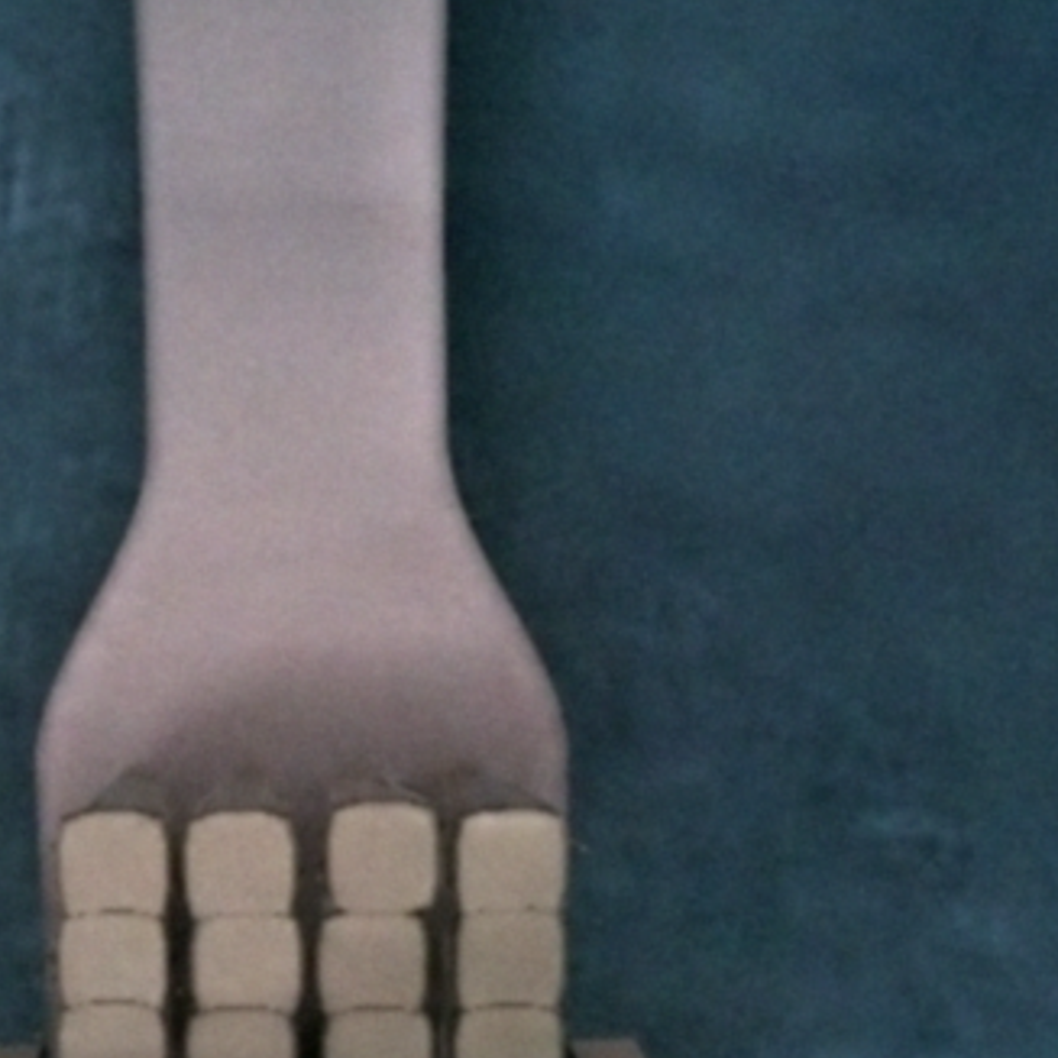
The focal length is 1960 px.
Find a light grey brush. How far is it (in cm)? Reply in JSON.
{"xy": [231, 749], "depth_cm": 13.6}
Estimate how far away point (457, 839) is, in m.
0.114
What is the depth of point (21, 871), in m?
0.168
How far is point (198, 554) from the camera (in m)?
0.134
